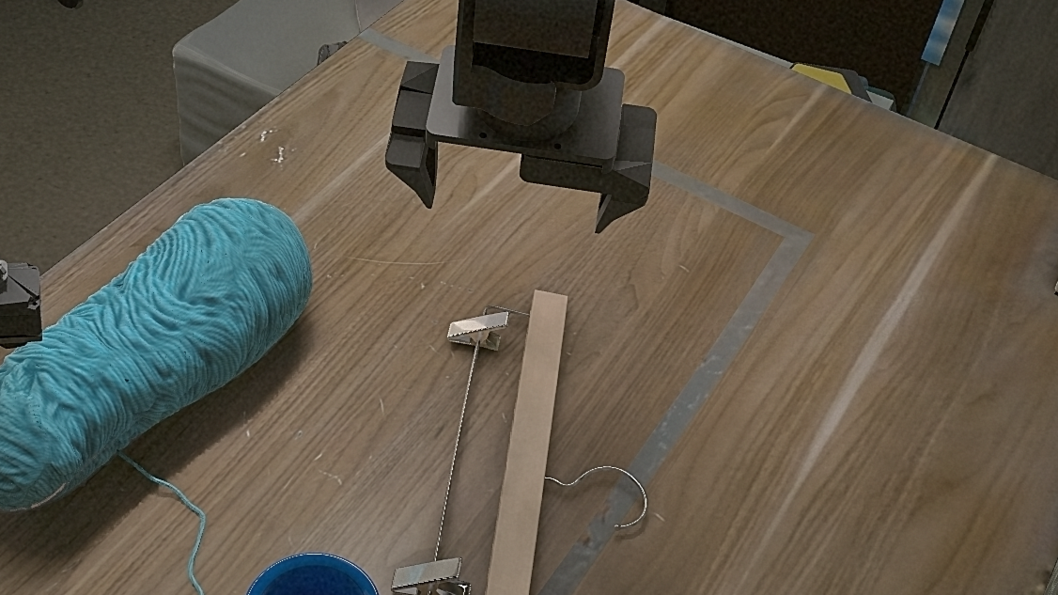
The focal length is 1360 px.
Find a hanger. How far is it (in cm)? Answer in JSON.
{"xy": [521, 530], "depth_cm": 90.1}
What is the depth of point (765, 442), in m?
0.993
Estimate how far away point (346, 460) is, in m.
0.947
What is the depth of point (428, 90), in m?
0.767
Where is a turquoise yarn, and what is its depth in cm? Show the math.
Location: (25, 424)
Edge pixels: (86, 299), (175, 413)
Span in pixels = sqrt((175 - 86)**2 + (413 - 299)**2) = 145 px
Real span ~ 9.5 cm
Depth = focal length * real span / span in pixels = 1360 * 9.5 / 145 = 89.1 cm
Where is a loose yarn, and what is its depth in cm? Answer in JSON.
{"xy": [200, 513], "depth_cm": 90.2}
